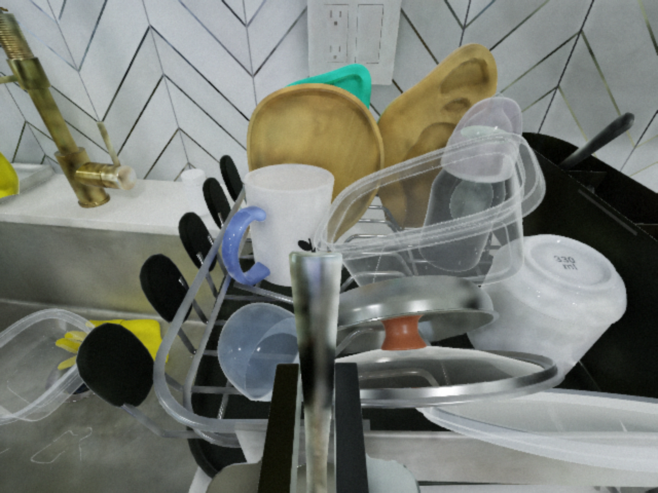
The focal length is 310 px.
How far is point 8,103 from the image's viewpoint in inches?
22.15

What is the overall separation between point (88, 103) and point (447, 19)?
0.594 meters

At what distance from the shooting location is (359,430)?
0.078 m

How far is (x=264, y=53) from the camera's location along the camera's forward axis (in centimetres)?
46.7

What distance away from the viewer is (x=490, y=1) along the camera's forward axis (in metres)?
0.401

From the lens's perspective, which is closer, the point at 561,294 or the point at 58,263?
the point at 561,294

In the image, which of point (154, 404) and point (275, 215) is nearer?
point (275, 215)

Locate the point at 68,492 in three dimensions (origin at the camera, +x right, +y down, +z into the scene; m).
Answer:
(-0.348, 0.329, 0.417)

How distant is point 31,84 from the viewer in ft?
1.404

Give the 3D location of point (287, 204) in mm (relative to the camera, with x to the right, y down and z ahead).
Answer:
(-35, -35, 261)

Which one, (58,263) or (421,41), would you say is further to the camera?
(58,263)

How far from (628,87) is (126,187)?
768 millimetres

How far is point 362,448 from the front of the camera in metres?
0.075

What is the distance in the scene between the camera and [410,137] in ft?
1.045

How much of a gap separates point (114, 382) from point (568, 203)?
35.8cm

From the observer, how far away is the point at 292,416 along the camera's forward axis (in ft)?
0.267

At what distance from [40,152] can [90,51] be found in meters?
0.261
